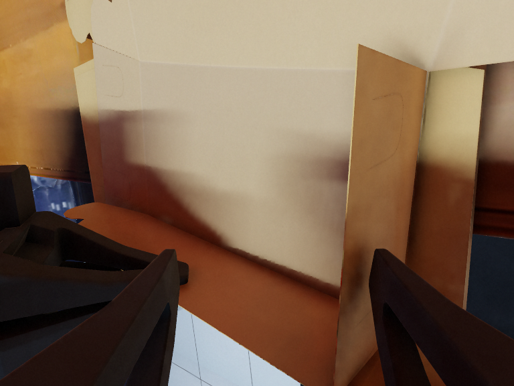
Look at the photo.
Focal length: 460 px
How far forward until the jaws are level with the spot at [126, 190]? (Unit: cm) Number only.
14.6
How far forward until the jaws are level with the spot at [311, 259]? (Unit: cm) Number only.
4.9
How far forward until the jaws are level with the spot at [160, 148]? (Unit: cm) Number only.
12.9
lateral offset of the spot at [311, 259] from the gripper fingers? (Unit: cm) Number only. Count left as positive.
-1.8
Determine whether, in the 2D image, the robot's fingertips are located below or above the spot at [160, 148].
below
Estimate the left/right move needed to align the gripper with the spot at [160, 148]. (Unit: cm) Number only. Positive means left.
5.8
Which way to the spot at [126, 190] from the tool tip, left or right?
left
